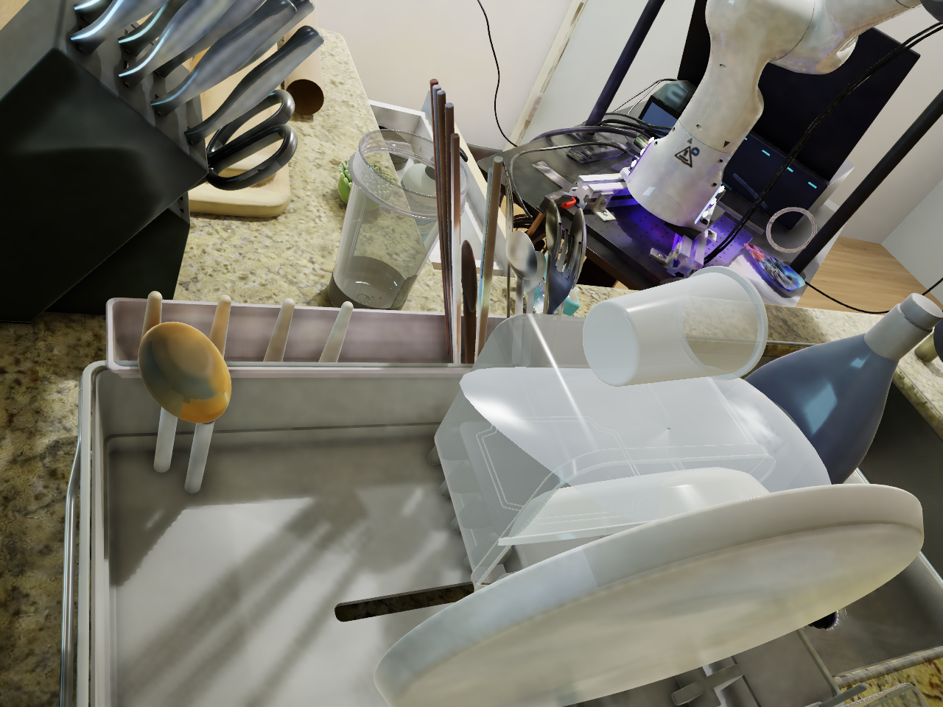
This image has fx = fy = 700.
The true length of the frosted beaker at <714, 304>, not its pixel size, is 4.4 in.
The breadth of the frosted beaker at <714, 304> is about 2.4 in.
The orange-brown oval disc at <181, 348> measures 1.8 in across.
